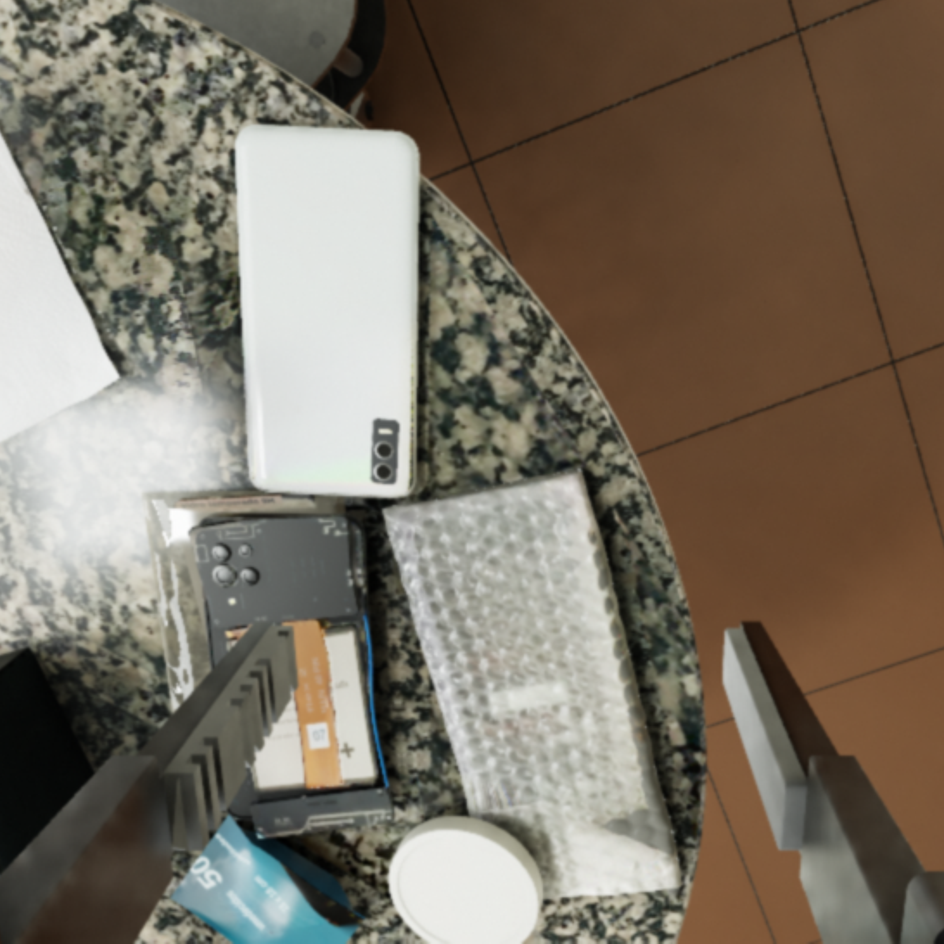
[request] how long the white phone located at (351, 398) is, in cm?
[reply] 15.6 cm.
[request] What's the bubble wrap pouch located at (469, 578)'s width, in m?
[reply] 0.095 m.
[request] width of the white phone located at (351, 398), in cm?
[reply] 7.4 cm.
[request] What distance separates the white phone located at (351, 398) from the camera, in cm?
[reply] 37.4 cm.
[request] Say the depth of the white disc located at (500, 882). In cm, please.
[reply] 41.9 cm.
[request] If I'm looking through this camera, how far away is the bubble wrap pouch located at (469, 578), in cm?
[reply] 39.2 cm.
